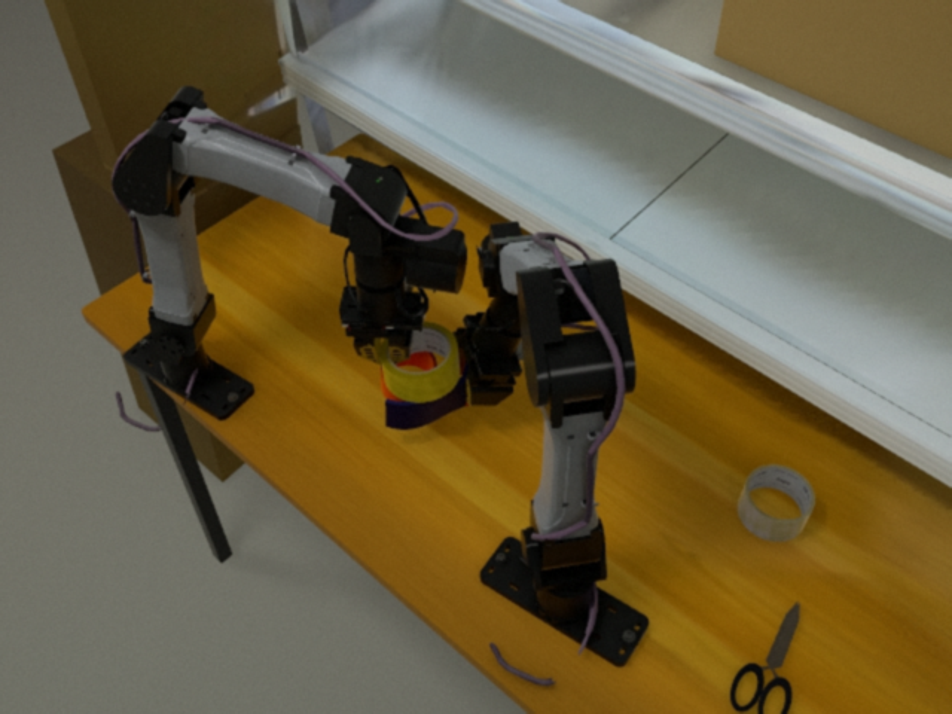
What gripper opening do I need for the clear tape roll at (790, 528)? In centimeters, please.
8.3 centimeters
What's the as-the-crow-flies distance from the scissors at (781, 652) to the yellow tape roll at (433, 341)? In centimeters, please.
56.1 centimeters
